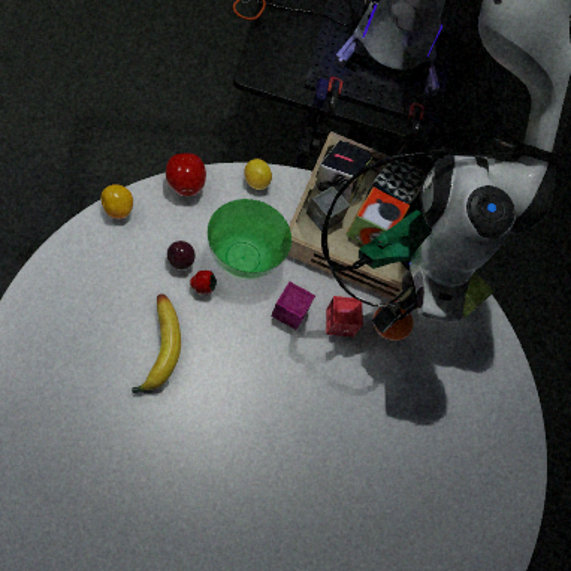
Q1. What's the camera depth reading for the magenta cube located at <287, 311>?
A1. Approximately 113.0 cm

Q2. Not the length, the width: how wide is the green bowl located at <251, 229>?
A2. Approximately 15.0 cm

